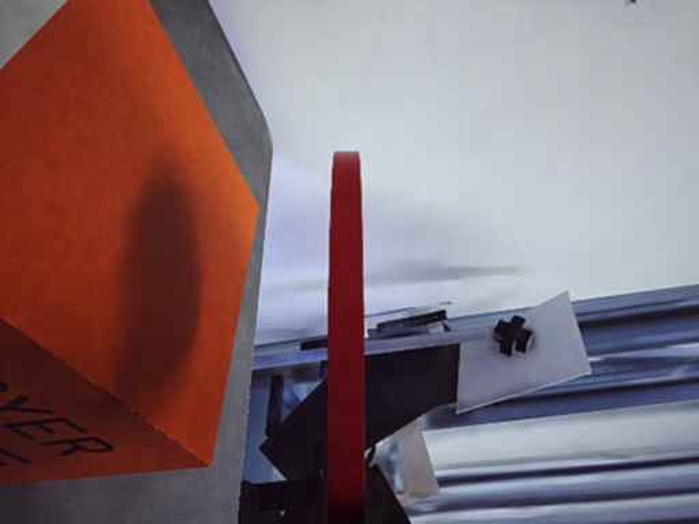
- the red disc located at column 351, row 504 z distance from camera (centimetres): 8
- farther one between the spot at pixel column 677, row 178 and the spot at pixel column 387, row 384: spot at pixel column 387, row 384
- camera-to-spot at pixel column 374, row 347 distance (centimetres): 92
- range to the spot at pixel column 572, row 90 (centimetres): 63
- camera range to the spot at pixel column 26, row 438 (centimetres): 16
